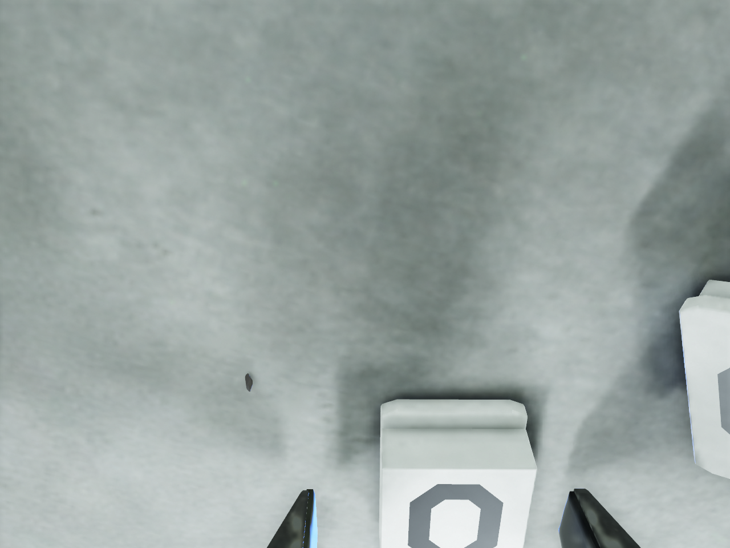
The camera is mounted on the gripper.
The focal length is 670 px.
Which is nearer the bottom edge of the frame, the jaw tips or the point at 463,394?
the jaw tips

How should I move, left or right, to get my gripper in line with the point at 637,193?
right

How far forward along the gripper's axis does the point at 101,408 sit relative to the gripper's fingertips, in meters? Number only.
0.008

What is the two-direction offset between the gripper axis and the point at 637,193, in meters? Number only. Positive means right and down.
0.023, -0.050

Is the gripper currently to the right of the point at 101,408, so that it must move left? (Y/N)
Y

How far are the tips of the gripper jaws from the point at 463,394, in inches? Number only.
0.8

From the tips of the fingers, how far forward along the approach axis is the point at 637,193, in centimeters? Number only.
0.7

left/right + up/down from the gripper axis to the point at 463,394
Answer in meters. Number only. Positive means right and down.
0.004, -0.017

